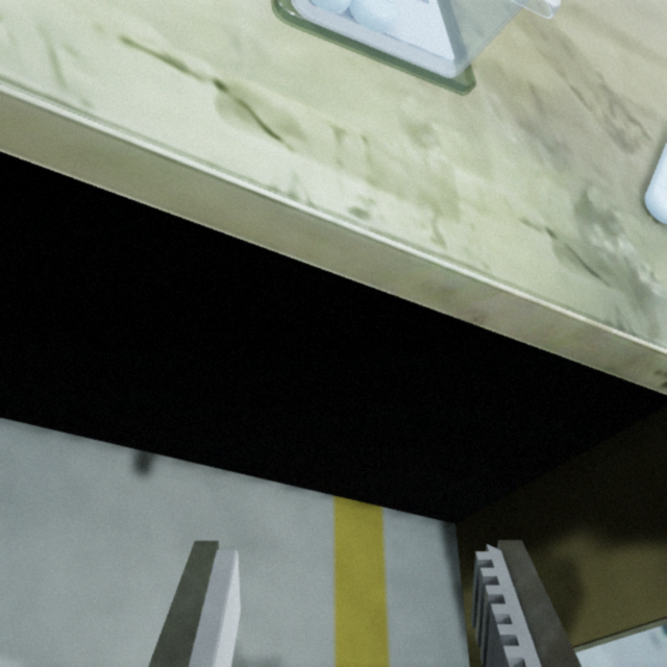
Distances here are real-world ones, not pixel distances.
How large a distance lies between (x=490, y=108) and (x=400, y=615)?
2.900 feet

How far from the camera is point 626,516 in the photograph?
38.31 inches

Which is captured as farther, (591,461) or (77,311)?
(591,461)

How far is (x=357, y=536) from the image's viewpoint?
1.162 metres

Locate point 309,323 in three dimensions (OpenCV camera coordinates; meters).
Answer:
(-0.026, -0.010, 0.827)

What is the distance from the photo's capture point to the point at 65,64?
0.896 feet

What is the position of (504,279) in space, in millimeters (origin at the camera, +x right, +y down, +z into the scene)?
(74, -23, 340)

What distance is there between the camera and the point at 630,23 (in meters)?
0.600

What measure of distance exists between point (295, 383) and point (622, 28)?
0.510 m

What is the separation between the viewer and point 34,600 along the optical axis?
2.935 ft

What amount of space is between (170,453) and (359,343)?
35.7 centimetres

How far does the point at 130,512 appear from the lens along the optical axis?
3.299 ft

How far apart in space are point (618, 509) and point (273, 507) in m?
0.459

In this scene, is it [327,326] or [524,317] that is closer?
[524,317]

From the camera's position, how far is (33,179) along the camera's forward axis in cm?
66.0

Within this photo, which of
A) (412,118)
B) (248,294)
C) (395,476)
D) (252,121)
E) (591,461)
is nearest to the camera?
(252,121)

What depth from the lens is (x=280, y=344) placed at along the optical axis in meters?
0.857
